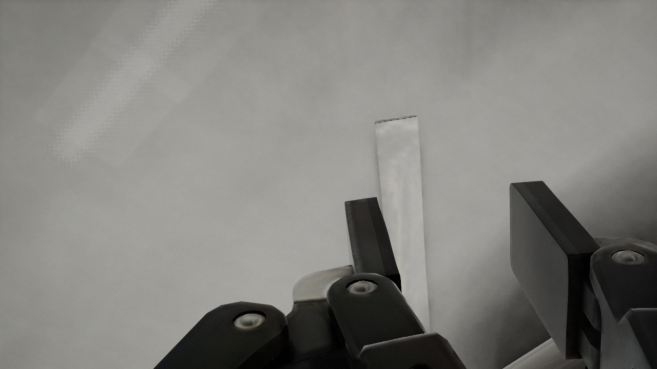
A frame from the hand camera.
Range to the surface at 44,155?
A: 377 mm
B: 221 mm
B: 221 mm
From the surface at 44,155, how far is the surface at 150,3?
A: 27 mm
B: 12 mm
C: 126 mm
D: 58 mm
D: 58 mm
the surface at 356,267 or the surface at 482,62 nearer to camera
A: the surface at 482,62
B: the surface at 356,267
B: the surface at 356,267
